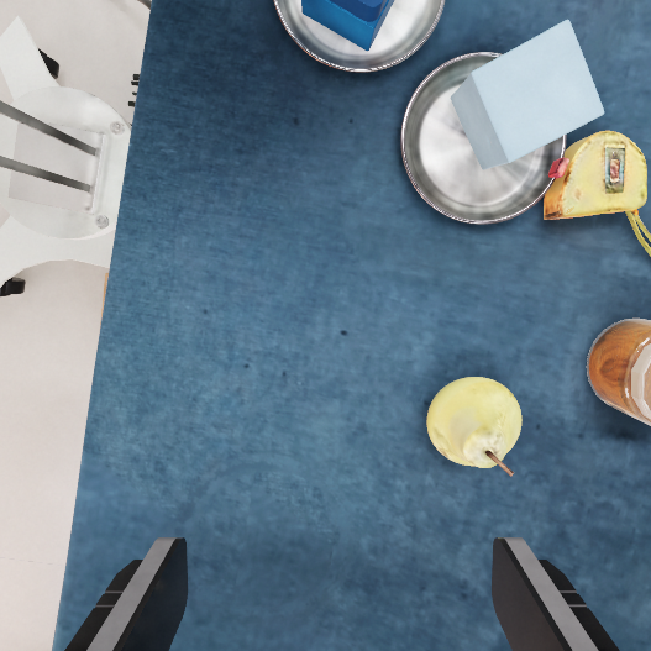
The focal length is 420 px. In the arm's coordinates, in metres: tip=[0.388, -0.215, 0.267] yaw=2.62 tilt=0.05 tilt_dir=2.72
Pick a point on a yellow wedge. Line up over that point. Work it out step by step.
Yellow wedge: pixel (584, 190)
Where the gripper would land: (321, 355)
Offset right in the picture ≈ 0.211 m
Offset up in the picture ≈ 0.139 m
Picture right, in the arm's axes = (cos(yaw), sin(yaw)) = (cos(2.62), sin(2.62)) = (-0.867, 0.498)
Picture up, in the arm's axes = (-sin(yaw), cos(yaw)) = (-0.498, -0.867)
Move = offset right × picture right + offset up × picture up = 0.211 × (-0.867, 0.498) + 0.139 × (-0.498, -0.867) = (-0.252, -0.015) m
New position = tip + move = (0.388, -0.215) + (-0.252, -0.015) = (0.136, -0.230) m
Distance to move = √((-0.252)² + (-0.015)²) = 0.252 m
Already lined up (within 0.02 m)? 0.252 ≥ 0.02, so no
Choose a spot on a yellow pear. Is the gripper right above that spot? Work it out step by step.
Yellow pear: pixel (467, 421)
Where the gripper would land: (321, 355)
Offset right in the picture ≈ 0.107 m
Offset up in the picture ≈ -0.036 m
Picture right, in the arm's axes = (cos(yaw), sin(yaw)) = (cos(2.62), sin(2.62)) = (-0.867, 0.498)
Picture up, in the arm's axes = (-sin(yaw), cos(yaw)) = (-0.498, -0.867)
Move = offset right × picture right + offset up × picture up = 0.107 × (-0.867, 0.498) + (-0.036) × (-0.498, -0.867) = (-0.075, 0.084) m
New position = tip + move = (0.388, -0.215) + (-0.075, 0.084) = (0.313, -0.131) m
Distance to move = √((-0.075)² + 0.084²) = 0.113 m
Lined up (within 0.02 m)? 0.113 ≥ 0.02, so no
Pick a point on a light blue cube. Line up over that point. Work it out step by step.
Light blue cube: pixel (544, 71)
Where the gripper would land: (321, 355)
Offset right in the picture ≈ 0.149 m
Offset up in the picture ≈ 0.211 m
Picture right, in the arm's axes = (cos(yaw), sin(yaw)) = (cos(2.62), sin(2.62)) = (-0.867, 0.498)
Picture up, in the arm's axes = (-sin(yaw), cos(yaw)) = (-0.498, -0.867)
Move = offset right × picture right + offset up × picture up = 0.149 × (-0.867, 0.498) + 0.211 × (-0.498, -0.867) = (-0.234, -0.109) m
New position = tip + move = (0.388, -0.215) + (-0.234, -0.109) = (0.154, -0.324) m
Distance to move = √((-0.234)² + (-0.109)²) = 0.258 m
Already lined up (within 0.02 m)? 0.258 ≥ 0.02, so no
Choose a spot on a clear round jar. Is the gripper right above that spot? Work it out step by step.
Clear round jar: pixel (623, 344)
Where the gripper would land: (321, 355)
Offset right in the picture ≈ 0.248 m
Offset up in the picture ≈ 0.014 m
Picture right, in the arm's axes = (cos(yaw), sin(yaw)) = (cos(2.62), sin(2.62)) = (-0.867, 0.498)
Picture up, in the arm's axes = (-sin(yaw), cos(yaw)) = (-0.498, -0.867)
Move = offset right × picture right + offset up × picture up = 0.248 × (-0.867, 0.498) + 0.014 × (-0.498, -0.867) = (-0.222, 0.111) m
New position = tip + move = (0.388, -0.215) + (-0.222, 0.111) = (0.166, -0.104) m
Distance to move = √((-0.222)² + 0.111²) = 0.248 m
Lined up (within 0.02 m)? 0.248 ≥ 0.02, so no
